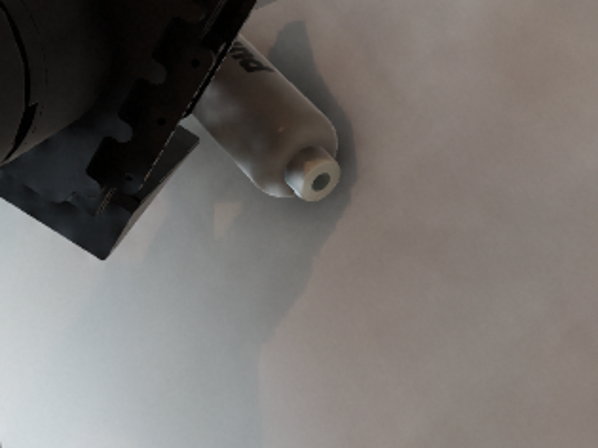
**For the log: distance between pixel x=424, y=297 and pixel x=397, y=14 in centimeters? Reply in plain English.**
The real-world distance between pixel x=424, y=297 and pixel x=397, y=14 is approximately 9.9 cm.

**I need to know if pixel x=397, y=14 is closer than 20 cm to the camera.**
No

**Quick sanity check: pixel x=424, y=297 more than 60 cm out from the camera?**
No

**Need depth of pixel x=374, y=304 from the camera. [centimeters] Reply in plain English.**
From the lens, pixel x=374, y=304 is about 31.6 cm away.

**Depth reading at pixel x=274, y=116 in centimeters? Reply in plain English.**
Pixel x=274, y=116 appears at a camera distance of 31.7 cm.

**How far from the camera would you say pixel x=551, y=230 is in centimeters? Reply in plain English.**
The camera's distance to pixel x=551, y=230 comes out to 27.6 cm.

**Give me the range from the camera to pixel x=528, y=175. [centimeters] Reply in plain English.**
The distance between the lens and pixel x=528, y=175 is 28.4 cm.

